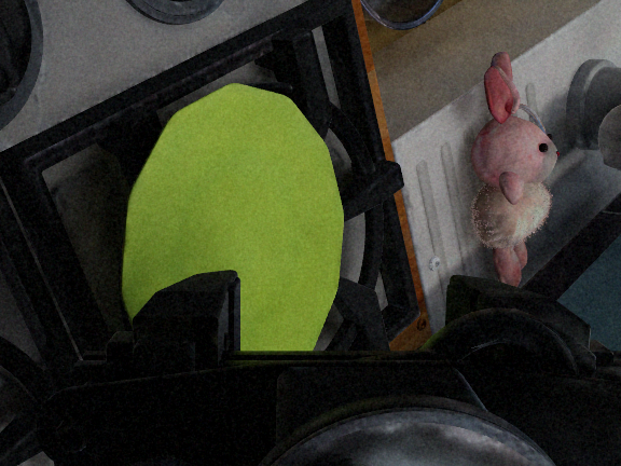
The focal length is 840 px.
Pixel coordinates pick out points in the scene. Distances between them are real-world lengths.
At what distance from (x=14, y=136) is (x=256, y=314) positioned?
0.090m

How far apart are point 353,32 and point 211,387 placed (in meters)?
0.190

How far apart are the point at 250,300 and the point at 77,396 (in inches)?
5.19

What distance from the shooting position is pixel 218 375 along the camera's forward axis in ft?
0.427

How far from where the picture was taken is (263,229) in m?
0.263

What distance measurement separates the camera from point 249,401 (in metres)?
0.131

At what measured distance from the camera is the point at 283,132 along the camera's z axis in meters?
0.260

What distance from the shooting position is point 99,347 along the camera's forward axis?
24.1 cm

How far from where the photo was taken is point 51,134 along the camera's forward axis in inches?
8.92

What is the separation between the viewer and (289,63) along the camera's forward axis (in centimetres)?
26.7

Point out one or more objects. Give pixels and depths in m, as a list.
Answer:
- pink plush bunny (512, 184): 0.367 m

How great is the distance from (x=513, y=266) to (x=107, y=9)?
0.795 feet

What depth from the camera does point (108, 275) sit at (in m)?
0.252

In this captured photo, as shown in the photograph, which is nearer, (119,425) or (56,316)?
(119,425)

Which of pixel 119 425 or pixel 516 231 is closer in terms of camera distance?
pixel 119 425

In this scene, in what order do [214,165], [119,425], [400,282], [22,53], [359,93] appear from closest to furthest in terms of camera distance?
[119,425] → [22,53] → [214,165] → [359,93] → [400,282]

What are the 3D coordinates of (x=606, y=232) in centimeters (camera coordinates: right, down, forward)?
(16.4, 0.0, 47.4)

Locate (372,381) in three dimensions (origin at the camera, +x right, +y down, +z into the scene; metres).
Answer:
(0.009, 0.021, 0.123)
